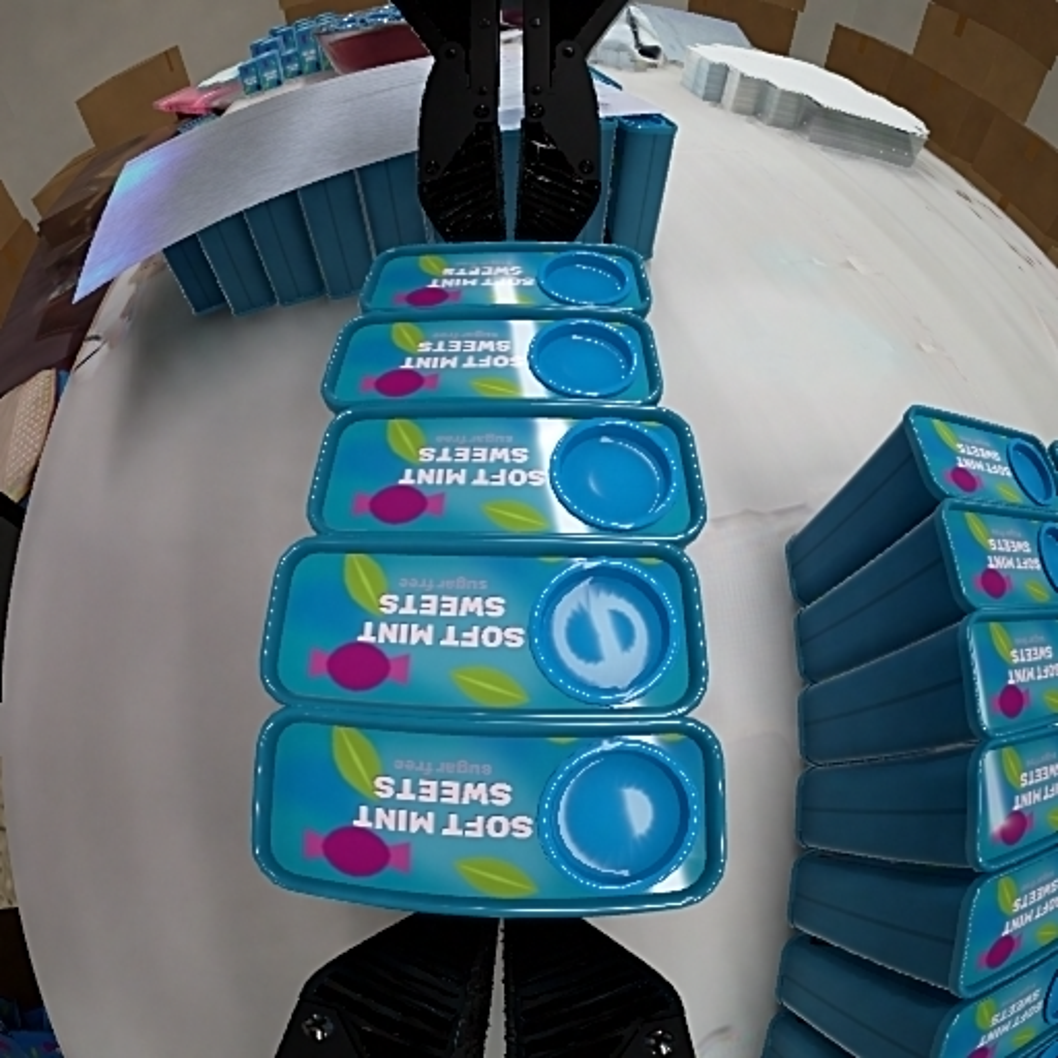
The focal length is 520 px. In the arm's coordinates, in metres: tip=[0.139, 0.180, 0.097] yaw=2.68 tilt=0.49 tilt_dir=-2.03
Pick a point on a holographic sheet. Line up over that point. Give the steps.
Holographic sheet: at (215, 166)
Spot straight below the gripper: (513, 844)
Offset right in the picture ≈ -0.179 m
Offset up in the picture ≈ 0.319 m
Picture right, in the arm's axes = (cos(yaw), sin(yaw)) = (cos(2.68), sin(2.68)) = (-0.895, 0.445)
Picture up, in the arm's axes = (-sin(yaw), cos(yaw)) = (-0.445, -0.895)
Move = offset right · picture right + offset up · picture up = -0.179 · (-0.895, 0.445) + 0.319 · (-0.445, -0.895) = (0.018, -0.365) m
Target = tip + move = (0.139, 0.180) + (0.018, -0.365) = (0.157, -0.185) m
Distance to move = √(0.018² + (-0.365)²) = 0.365 m
Lined up before moving (within 0.02 m)? 0.365 ≥ 0.02, so no
